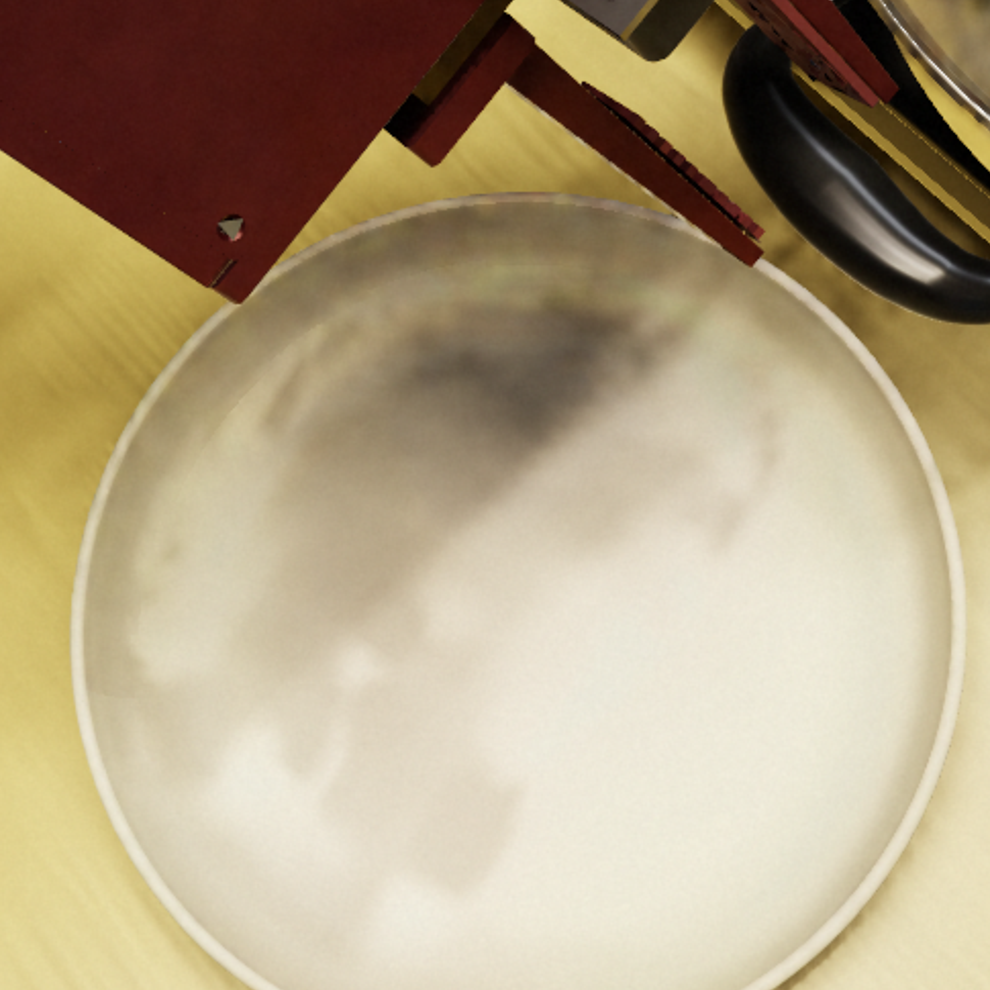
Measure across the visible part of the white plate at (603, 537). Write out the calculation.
Actual size ≈ 21.2 cm
Edge pixels: (118, 438), (916, 826)
Apparent size = √((916 − 118)² + (826 − 438)²) = 887 px
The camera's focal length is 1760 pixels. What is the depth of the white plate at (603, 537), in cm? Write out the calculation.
Depth = focal length × actual size ÷ apparent size = 1760 × 21.2 ÷ 887 = 42.1 cm
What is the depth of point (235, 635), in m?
0.45
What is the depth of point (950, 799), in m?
0.41
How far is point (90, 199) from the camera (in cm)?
25.9
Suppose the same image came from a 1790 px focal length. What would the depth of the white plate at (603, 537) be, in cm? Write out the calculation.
Depth = focal length × actual size ÷ apparent size = 1790 × 21.2 ÷ 887 = 42.8 cm
